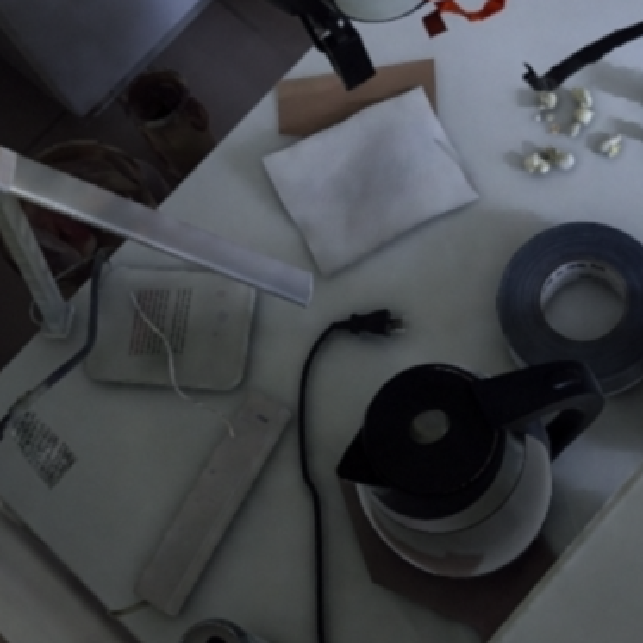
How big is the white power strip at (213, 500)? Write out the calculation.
Real size ≈ 20.5 cm
Opposite edges: (153, 604), (273, 400)
Apparent size = √((273 − 153)² + (604 − 400)²) = 237 px
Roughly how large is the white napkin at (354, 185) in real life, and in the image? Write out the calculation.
Real size ≈ 17.1 cm
Opposite edges: (293, 218), (446, 137)
Apparent size = √((446 − 293)² + (218 − 137)²) = 173 px
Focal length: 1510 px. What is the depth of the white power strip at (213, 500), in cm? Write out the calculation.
Distance = focal length × real size / apparent size = 1510 × 20.5 / 237 = 130.6 cm
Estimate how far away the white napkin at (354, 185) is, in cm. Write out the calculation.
Distance = focal length × real size / apparent size = 1510 × 17.1 / 173 = 149.3 cm
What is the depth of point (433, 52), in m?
1.55
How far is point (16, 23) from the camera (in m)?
2.13
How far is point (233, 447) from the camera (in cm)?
137.0
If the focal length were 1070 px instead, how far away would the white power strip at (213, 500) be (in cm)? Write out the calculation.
Distance = focal length × real size / apparent size = 1070 × 20.5 / 237 = 92.6 cm
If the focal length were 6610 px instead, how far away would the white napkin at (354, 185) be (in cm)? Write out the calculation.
Distance = focal length × real size / apparent size = 6610 × 17.1 / 173 = 653.4 cm
